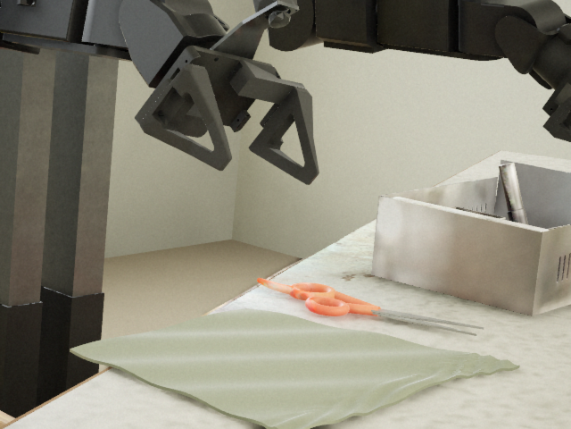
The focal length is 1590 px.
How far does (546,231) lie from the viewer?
128.8 cm

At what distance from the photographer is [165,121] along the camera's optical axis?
122.0 centimetres

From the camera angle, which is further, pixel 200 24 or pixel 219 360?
pixel 200 24

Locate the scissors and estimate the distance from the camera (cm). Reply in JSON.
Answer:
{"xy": [316, 292], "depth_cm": 127.5}

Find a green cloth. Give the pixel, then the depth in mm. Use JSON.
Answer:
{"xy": [318, 390], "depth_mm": 1030}

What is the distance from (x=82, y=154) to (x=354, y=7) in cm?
35.7

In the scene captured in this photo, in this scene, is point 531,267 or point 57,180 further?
point 57,180

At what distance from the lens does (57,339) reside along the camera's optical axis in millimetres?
1897

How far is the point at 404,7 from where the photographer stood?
1.773 metres

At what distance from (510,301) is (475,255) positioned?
4.9cm

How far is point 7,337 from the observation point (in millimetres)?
1812

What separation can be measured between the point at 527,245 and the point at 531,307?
0.166 feet

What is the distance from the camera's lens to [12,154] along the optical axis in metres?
1.779

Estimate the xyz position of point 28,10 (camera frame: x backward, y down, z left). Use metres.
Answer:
(-1.398, -0.179, 0.226)

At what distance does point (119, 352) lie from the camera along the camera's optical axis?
1.078 m

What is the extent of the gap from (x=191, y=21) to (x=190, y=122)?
84 millimetres

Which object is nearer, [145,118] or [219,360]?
[219,360]

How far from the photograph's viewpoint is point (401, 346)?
1.162 metres

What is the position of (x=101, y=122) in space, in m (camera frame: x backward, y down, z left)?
(-1.855, -0.107, 0.215)
